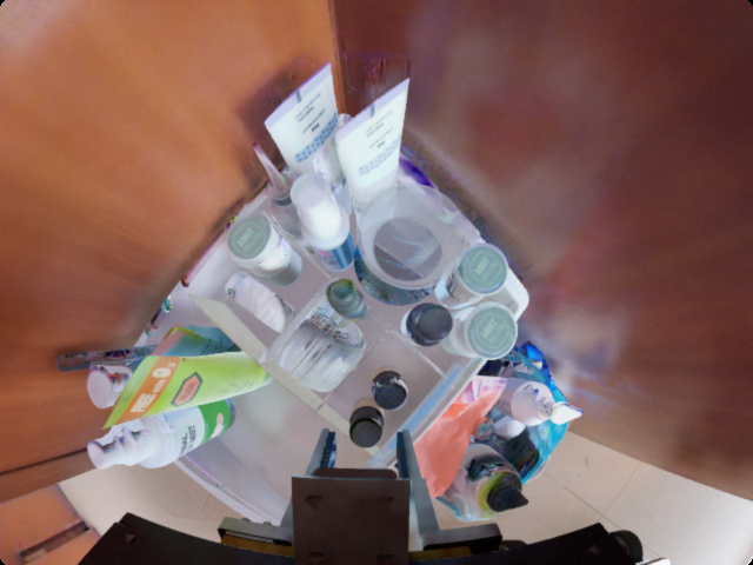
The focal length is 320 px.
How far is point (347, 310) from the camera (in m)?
0.197
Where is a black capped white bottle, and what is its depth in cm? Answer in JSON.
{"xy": [422, 324], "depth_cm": 17.2}
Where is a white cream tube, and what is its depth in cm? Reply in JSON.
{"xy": [379, 145], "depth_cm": 14.5}
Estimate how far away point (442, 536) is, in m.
0.077
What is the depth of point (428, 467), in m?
0.296
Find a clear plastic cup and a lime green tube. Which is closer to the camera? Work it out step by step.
Clear plastic cup: at (392, 232), depth ≈ 17.2 cm
Lime green tube: at (150, 379), depth ≈ 10.1 cm
Depths: 10.1 < 17.2
Closer: lime green tube
